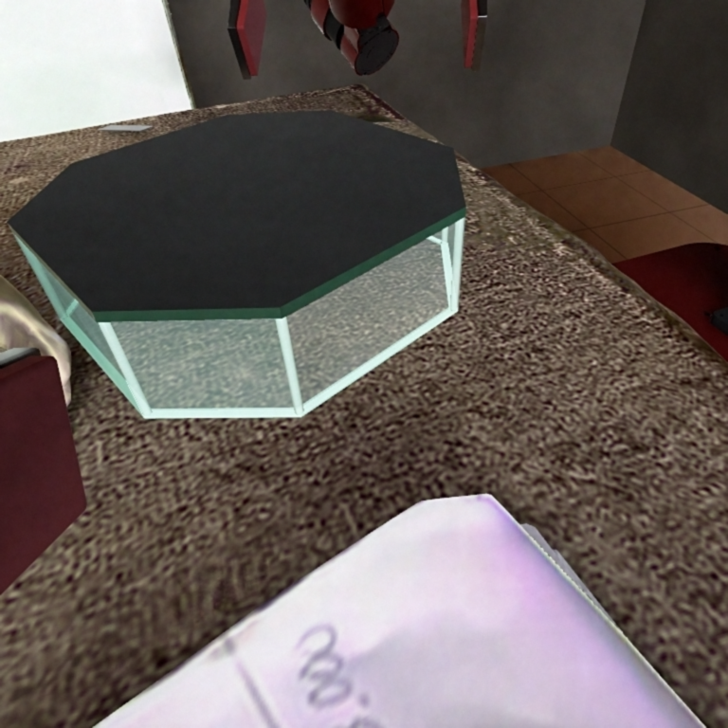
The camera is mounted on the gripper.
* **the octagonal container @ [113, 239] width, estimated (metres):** 0.128
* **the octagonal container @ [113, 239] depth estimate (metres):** 0.162
